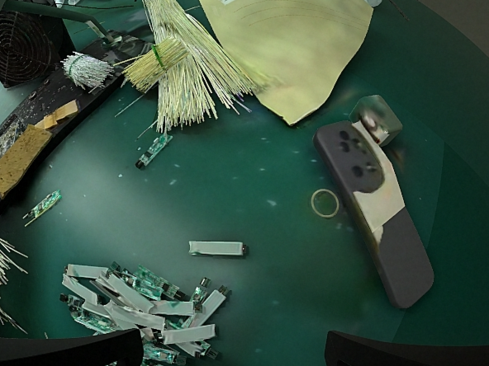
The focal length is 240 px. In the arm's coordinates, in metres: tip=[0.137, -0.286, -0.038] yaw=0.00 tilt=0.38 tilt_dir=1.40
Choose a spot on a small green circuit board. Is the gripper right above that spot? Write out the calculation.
Small green circuit board: at (144, 274)
Going straight down, the gripper lands at: (229, 327)
Error right in the picture ≈ -0.055 m
Error up in the picture ≈ 0.032 m
Picture right, in the arm's axes = (cos(yaw), sin(yaw)) = (cos(0.00), sin(0.00)) = (1.000, 0.000)
Picture up, in the arm's axes = (-sin(yaw), cos(yaw)) = (0.000, 1.000)
Move = error right × picture right + error up × picture up = -0.055 × (1.000, 0.000) + 0.032 × (0.000, 1.000) = (-0.055, 0.032) m
New position = tip + move = (0.137, -0.286) + (-0.055, 0.032) = (0.082, -0.254) m
Length of the move = √((-0.055)² + 0.032²) = 0.064 m
Lined up (within 0.02 m)? 0.064 ≥ 0.02, so no
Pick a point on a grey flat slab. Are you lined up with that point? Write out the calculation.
Grey flat slab: at (125, 310)
Going straight down, the gripper lands at: (229, 327)
Error right in the picture ≈ -0.064 m
Error up in the picture ≈ 0.008 m
Picture right, in the arm's axes = (cos(yaw), sin(yaw)) = (cos(0.00), sin(0.00)) = (1.000, 0.000)
Picture up, in the arm's axes = (-sin(yaw), cos(yaw)) = (0.000, 1.000)
Move = error right × picture right + error up × picture up = -0.064 × (1.000, 0.000) + 0.008 × (0.000, 1.000) = (-0.064, 0.008) m
New position = tip + move = (0.137, -0.286) + (-0.064, 0.008) = (0.073, -0.278) m
Length of the move = √((-0.064)² + 0.008²) = 0.064 m
Lined up (within 0.02 m)? 0.064 ≥ 0.02, so no
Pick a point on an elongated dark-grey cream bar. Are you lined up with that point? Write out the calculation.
Elongated dark-grey cream bar: at (363, 175)
Going straight down, the gripper lands at: (229, 327)
Error right in the picture ≈ 0.100 m
Error up in the picture ≈ 0.104 m
Picture right, in the arm's axes = (cos(yaw), sin(yaw)) = (cos(0.00), sin(0.00)) = (1.000, 0.000)
Picture up, in the arm's axes = (-sin(yaw), cos(yaw)) = (0.000, 1.000)
Move = error right × picture right + error up × picture up = 0.100 × (1.000, 0.000) + 0.104 × (0.000, 1.000) = (0.100, 0.104) m
New position = tip + move = (0.137, -0.286) + (0.100, 0.104) = (0.237, -0.182) m
Length of the move = √(0.100² + 0.104²) = 0.144 m
Lined up (within 0.02 m)? 0.144 ≥ 0.02, so no
